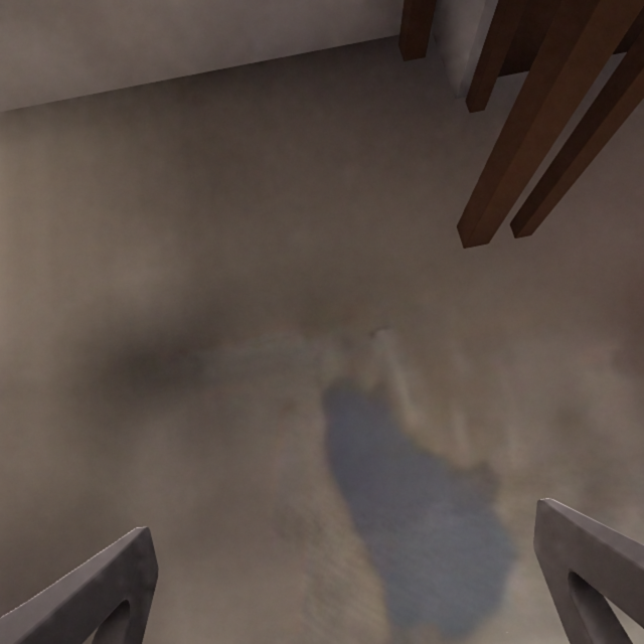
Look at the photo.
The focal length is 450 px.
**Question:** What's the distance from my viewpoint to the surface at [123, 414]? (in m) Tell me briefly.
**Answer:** It's about 0.958 metres away.

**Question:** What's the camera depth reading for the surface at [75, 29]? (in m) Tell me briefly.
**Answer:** The surface at [75, 29] sits about 1.052 metres away.

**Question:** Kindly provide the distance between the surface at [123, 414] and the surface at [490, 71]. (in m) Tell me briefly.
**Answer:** ~1.108 metres

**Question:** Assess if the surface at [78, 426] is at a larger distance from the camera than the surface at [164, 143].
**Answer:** Nope

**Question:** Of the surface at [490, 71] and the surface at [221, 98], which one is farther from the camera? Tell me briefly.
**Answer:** The surface at [221, 98], by depth.

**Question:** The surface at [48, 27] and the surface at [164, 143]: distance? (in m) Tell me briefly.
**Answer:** Close to 0.333 metres.

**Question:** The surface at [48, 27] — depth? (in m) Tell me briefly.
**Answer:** The camera is 1.036 metres from the surface at [48, 27].

